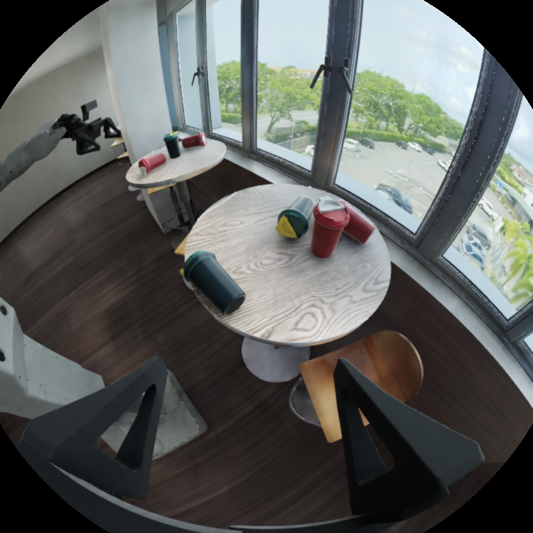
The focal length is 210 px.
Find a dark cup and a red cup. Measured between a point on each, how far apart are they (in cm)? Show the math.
Dark cup: pixel (175, 152), depth ≈ 97.5 cm
Red cup: pixel (332, 222), depth ≈ 43.7 cm
Difference in the image plane ≈ 82.9 cm
Depth difference = 97.5 − 43.7 = 53.8 cm
Straight-line distance = √(difference in the image plane² + depth difference²) = √(82.9² + 53.8²) = 98.8 cm
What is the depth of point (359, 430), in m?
0.07
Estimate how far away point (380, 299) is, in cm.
46.8
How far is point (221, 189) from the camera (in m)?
1.44
